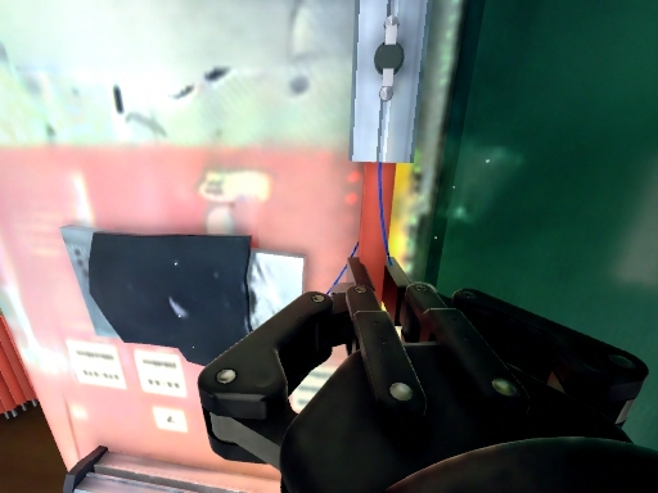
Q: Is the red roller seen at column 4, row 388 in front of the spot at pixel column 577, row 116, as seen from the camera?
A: No.
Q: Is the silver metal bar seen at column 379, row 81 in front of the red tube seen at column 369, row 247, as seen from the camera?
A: Yes.
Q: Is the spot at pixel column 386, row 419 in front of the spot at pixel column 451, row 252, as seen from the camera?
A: Yes.
